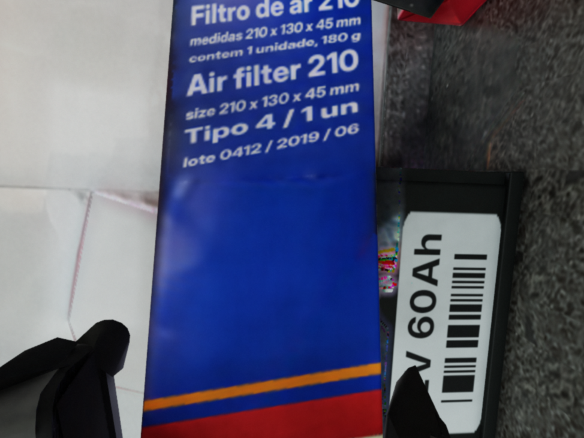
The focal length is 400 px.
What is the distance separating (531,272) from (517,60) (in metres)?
0.153

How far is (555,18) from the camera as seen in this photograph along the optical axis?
25.6 cm

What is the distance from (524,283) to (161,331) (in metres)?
0.264

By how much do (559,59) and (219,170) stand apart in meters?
0.254

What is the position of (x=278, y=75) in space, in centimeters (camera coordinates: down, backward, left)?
(-3.8, -10.8, 0.4)

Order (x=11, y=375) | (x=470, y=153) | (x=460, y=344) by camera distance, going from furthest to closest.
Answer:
1. (x=470, y=153)
2. (x=460, y=344)
3. (x=11, y=375)

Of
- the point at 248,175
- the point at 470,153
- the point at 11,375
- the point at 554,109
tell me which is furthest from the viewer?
the point at 470,153

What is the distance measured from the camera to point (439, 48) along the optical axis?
414 millimetres

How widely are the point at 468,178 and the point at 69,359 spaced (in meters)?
0.265

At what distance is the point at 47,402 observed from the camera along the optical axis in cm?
7.8

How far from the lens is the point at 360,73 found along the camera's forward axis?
108 mm

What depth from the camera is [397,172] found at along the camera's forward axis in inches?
10.82

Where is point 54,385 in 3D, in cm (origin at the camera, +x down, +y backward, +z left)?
(3.4, -8.2, 4.8)

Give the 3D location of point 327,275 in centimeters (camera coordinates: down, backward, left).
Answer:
(1.4, -9.9, -0.9)

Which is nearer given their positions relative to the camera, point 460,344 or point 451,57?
point 460,344

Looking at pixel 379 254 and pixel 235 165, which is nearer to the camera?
pixel 235 165

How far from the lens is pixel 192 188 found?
10.3cm

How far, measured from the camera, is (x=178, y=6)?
0.367 feet

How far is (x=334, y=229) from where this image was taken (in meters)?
0.101

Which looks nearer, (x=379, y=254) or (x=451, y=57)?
(x=379, y=254)

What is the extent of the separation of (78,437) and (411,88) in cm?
43.1

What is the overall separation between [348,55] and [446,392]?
0.901 feet

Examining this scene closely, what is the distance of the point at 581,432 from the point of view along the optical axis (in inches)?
8.91
